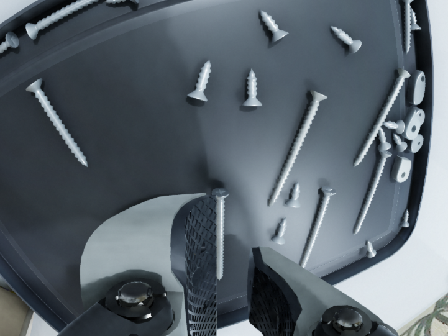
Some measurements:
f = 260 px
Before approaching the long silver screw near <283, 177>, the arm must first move 2cm to the right and 3cm up.
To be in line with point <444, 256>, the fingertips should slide 23cm to the right.
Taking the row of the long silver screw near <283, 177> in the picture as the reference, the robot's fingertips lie below it.
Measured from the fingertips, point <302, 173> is 4cm away.
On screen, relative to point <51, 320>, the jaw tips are higher.
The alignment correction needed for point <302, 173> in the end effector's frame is 3cm to the right and 3cm up.
